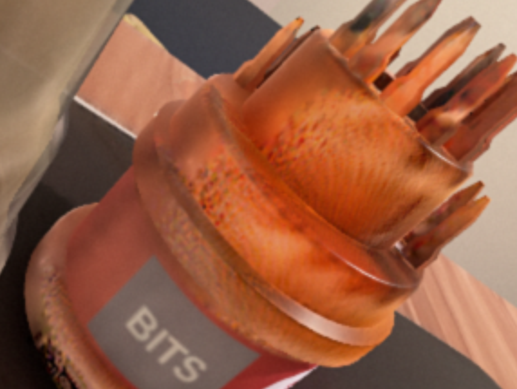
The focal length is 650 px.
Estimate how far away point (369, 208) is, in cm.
9.0
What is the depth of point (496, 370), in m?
0.23
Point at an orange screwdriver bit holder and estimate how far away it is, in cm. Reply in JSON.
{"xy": [300, 178], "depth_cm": 9.1}
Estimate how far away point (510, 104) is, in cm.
8.7
